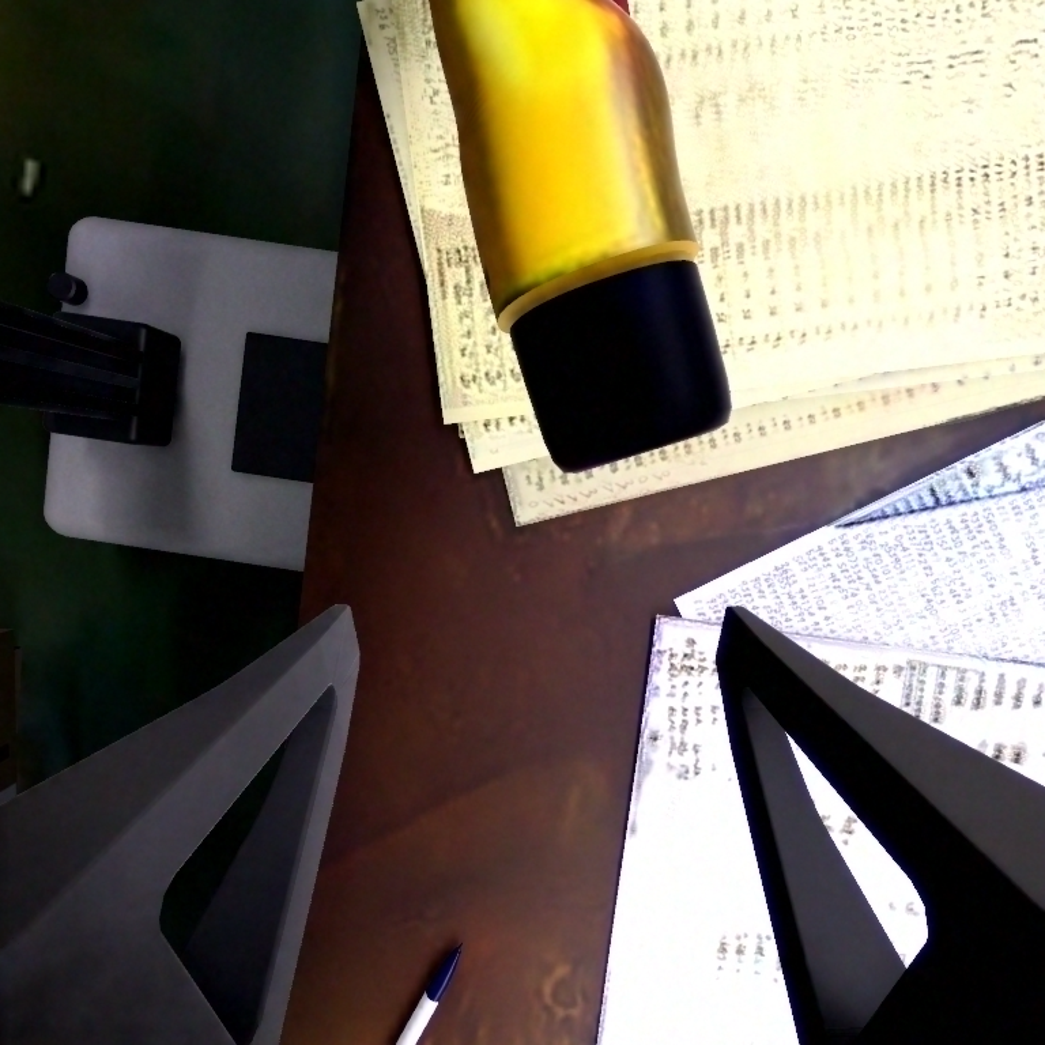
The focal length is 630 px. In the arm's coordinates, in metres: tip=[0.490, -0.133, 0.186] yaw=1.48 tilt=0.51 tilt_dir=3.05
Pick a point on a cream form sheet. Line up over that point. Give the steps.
Cream form sheet: at (376, 27)
Where the gripper would land: (534, 542)
Error right in the image ≈ -0.065 m
Error up in the image ≈ 0.211 m
Image right, in the arm's axes = (cos(yaw), sin(yaw)) = (cos(1.48), sin(1.48)) = (0.091, 0.996)
Image up, in the arm's axes = (-sin(yaw), cos(yaw)) = (-0.996, 0.091)
Move = error right × image right + error up × image up = -0.065 × (0.091, 0.996) + 0.211 × (-0.996, 0.091) = (-0.216, -0.046) m
Goal = tip + move = (0.490, -0.133) + (-0.216, -0.046) = (0.274, -0.179) m
Distance to move = √((-0.216)² + (-0.046)²) = 0.221 m
Lined up already (within 0.02 m)? 0.221 ≥ 0.02, so no
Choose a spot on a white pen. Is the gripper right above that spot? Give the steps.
White pen: at (444, 977)
Where the gripper would land: (534, 542)
Error right in the image ≈ -0.040 m
Error up in the image ≈ -0.196 m
Image right, in the arm's axes = (cos(yaw), sin(yaw)) = (cos(1.48), sin(1.48)) = (0.091, 0.996)
Image up, in the arm's axes = (-sin(yaw), cos(yaw)) = (-0.996, 0.091)
Move = error right × image right + error up × image up = -0.040 × (0.091, 0.996) + (-0.196) × (-0.996, 0.091) = (0.192, -0.058) m
Goal = tip + move = (0.490, -0.133) + (0.192, -0.058) = (0.682, -0.191) m
Distance to move = √(0.192² + (-0.058)²) = 0.201 m
Lined up (within 0.02 m)? 0.201 ≥ 0.02, so no
